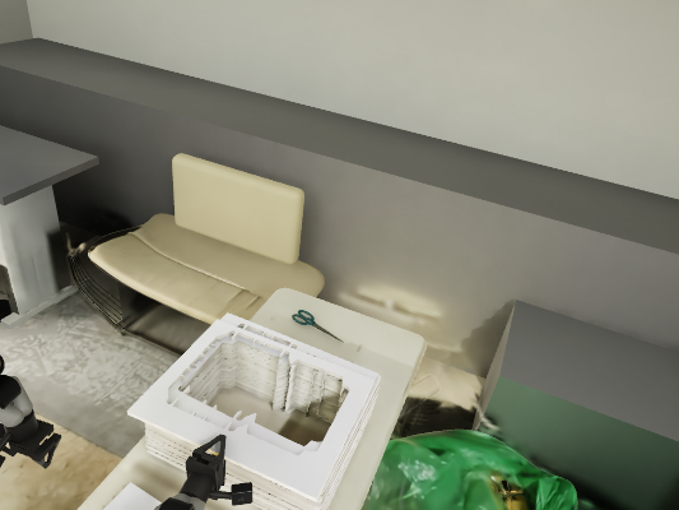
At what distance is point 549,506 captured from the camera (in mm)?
1644

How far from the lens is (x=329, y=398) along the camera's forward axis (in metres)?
1.429

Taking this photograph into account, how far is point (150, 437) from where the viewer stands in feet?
4.227

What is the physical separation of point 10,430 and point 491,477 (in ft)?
4.675

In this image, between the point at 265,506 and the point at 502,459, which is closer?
the point at 265,506

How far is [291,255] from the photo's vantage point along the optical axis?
254.8 centimetres

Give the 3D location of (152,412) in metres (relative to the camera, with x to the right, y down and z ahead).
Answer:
(-0.421, 0.353, 1.187)

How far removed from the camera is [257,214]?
8.208 ft

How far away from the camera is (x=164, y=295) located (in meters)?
2.323

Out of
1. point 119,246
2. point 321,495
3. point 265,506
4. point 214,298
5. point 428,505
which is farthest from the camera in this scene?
point 119,246

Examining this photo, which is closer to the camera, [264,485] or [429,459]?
[264,485]

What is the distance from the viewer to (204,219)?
104.26 inches

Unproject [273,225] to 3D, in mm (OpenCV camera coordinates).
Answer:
(-313, -141, 2495)

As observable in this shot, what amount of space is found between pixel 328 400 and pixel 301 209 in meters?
1.180

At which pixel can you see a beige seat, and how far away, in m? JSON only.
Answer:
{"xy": [246, 226], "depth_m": 2.562}

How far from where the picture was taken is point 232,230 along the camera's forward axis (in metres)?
2.608

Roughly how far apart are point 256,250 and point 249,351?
3.962ft

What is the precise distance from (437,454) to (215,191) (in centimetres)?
153.5
